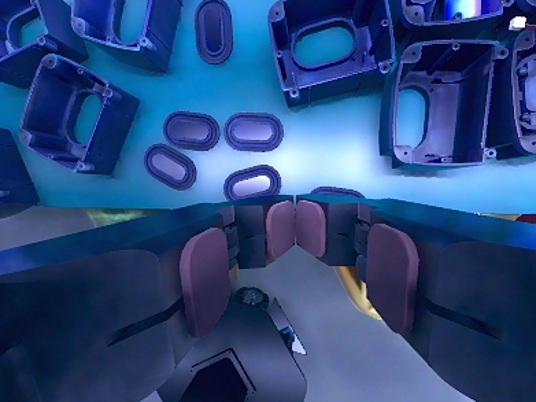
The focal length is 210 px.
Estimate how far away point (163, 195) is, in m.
0.19
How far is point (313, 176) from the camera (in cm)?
17.3
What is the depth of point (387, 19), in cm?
13.0
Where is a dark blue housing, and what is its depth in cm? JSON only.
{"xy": [55, 77], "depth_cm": 16.5}
